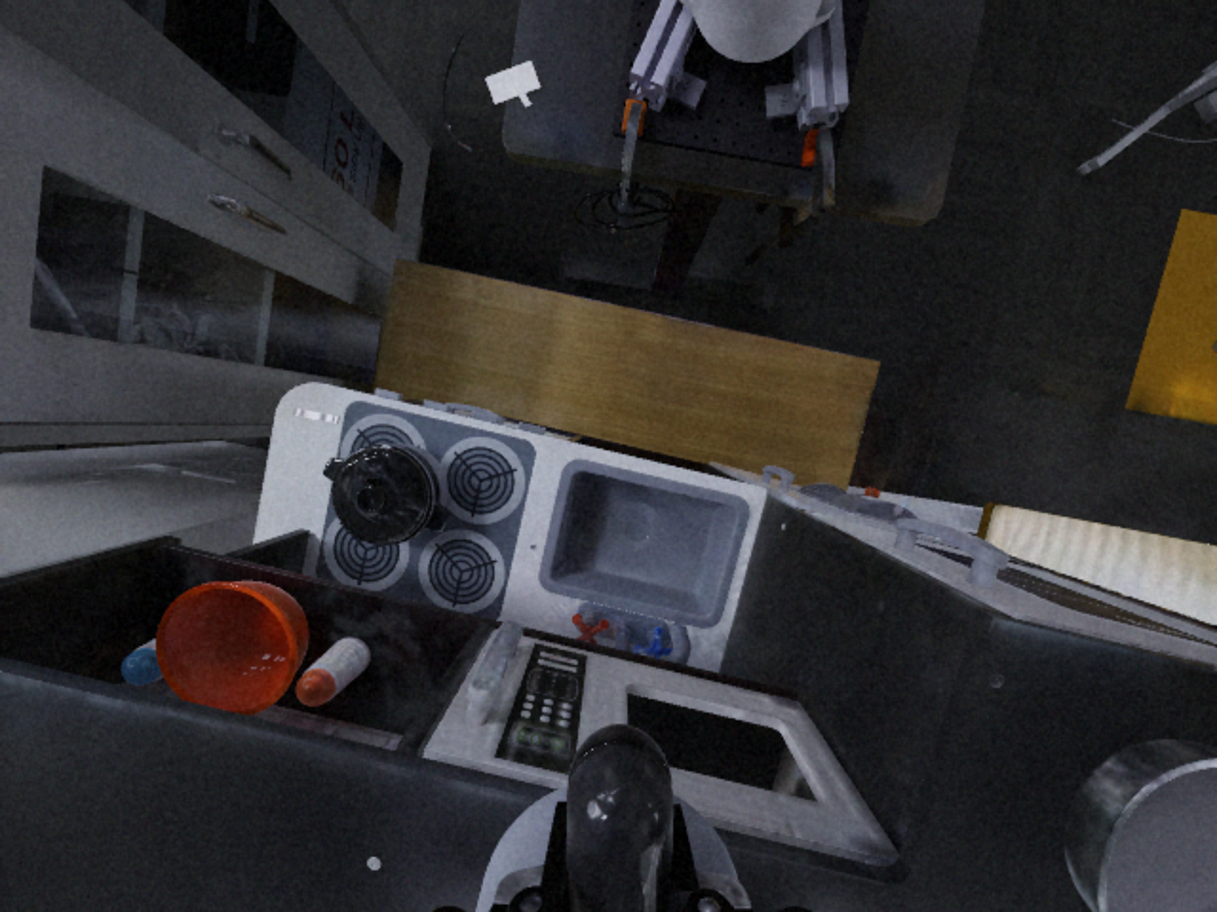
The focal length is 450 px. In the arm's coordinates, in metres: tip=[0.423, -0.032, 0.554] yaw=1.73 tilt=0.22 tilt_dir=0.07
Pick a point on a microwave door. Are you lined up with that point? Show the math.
Microwave door: pixel (755, 772)
Spot straight below the gripper: (617, 511)
Offset right in the picture ≈ 0.095 m
Offset up in the picture ≈ -0.106 m
Picture right, in the arm's axes = (cos(yaw), sin(yaw)) = (cos(1.73), sin(1.73)) = (-0.159, 0.987)
Picture up, in the arm's axes = (-sin(yaw), cos(yaw)) = (-0.987, -0.159)
Move = offset right * picture right + offset up * picture up = 0.095 * (-0.159, 0.987) + (-0.106) * (-0.987, -0.159) = (0.090, 0.111) m
Goal = tip + move = (0.423, -0.032) + (0.090, 0.111) = (0.513, 0.079) m
Distance to move = sqrt(0.090^2 + 0.111^2) = 0.143 m
Lined up (within 0.02 m)? 0.143 >= 0.02, so no
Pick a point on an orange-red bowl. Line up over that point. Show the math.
Orange-red bowl: pixel (240, 626)
Spot straight below the gripper: (617, 511)
Offset right in the picture ≈ -0.329 m
Offset up in the picture ≈ -0.042 m
Picture right, in the arm's axes = (cos(yaw), sin(yaw)) = (cos(1.73), sin(1.73)) = (-0.159, 0.987)
Picture up, in the arm's axes = (-sin(yaw), cos(yaw)) = (-0.987, -0.159)
Move = offset right * picture right + offset up * picture up = -0.329 * (-0.159, 0.987) + (-0.042) * (-0.987, -0.159) = (0.094, -0.318) m
Goal = tip + move = (0.423, -0.032) + (0.094, -0.318) = (0.517, -0.350) m
Distance to move = sqrt(0.094^2 + (-0.318)^2) = 0.332 m
Already lined up (within 0.02 m)? 0.332 >= 0.02, so no
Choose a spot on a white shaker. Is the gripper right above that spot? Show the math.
White shaker: pixel (335, 669)
Spot straight below the gripper: (617, 511)
Offset right in the picture ≈ -0.227 m
Offset up in the picture ≈ -0.064 m
Picture right, in the arm's axes = (cos(yaw), sin(yaw)) = (cos(1.73), sin(1.73)) = (-0.159, 0.987)
Picture up, in the arm's axes = (-sin(yaw), cos(yaw)) = (-0.987, -0.159)
Move = offset right * picture right + offset up * picture up = -0.227 * (-0.159, 0.987) + (-0.064) * (-0.987, -0.159) = (0.099, -0.214) m
Goal = tip + move = (0.423, -0.032) + (0.099, -0.214) = (0.522, -0.246) m
Distance to move = sqrt(0.099^2 + (-0.214)^2) = 0.236 m
Lined up (within 0.02 m)? 0.236 >= 0.02, so no
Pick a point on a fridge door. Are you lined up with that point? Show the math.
Fridge door: pixel (982, 561)
Spot straight below the gripper: (617, 511)
Offset right in the picture ≈ 0.234 m
Offset up in the picture ≈ 0.044 m, after correcting for the viewing angle (in raw pixels, the point is below the landing spot)
Picture right, in the arm's axes = (cos(yaw), sin(yaw)) = (cos(1.73), sin(1.73)) = (-0.159, 0.987)
Picture up, in the arm's axes = (-sin(yaw), cos(yaw)) = (-0.987, -0.159)
Move = offset right * picture right + offset up * picture up = 0.234 * (-0.159, 0.987) + 0.044 * (-0.987, -0.159) = (-0.081, 0.224) m
Goal = tip + move = (0.423, -0.032) + (-0.081, 0.224) = (0.342, 0.192) m
Distance to move = sqrt((-0.081)^2 + 0.224^2) = 0.238 m
Lined up (within 0.02 m)? 0.238 >= 0.02, so no
